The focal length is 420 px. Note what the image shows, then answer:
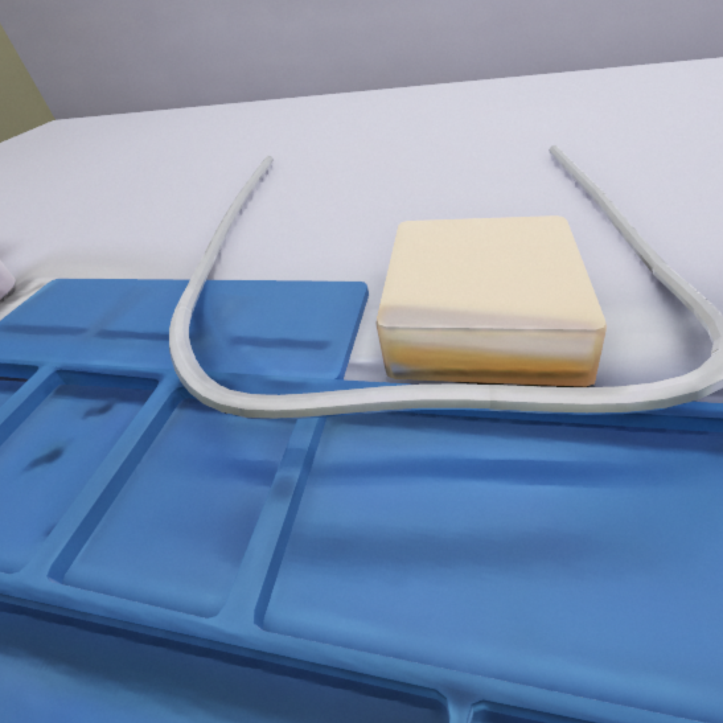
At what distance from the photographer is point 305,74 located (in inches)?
11.39

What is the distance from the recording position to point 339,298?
12.9 centimetres

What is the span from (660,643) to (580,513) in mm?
18

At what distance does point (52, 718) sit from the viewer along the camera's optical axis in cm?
8.5

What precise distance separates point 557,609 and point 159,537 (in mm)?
72

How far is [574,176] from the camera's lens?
0.499ft

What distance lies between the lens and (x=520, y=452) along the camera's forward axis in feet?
0.30

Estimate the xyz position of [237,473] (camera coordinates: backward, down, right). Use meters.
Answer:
(-0.102, 0.018, -0.025)

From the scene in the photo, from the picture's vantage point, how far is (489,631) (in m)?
0.08

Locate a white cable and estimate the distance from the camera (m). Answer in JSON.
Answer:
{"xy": [414, 394], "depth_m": 0.083}

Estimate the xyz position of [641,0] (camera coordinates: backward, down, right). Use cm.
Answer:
(-20.5, -24.2, 18.9)

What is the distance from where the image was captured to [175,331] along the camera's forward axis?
10.7 centimetres

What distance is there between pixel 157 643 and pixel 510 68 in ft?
1.13

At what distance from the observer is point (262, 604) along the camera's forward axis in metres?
0.09
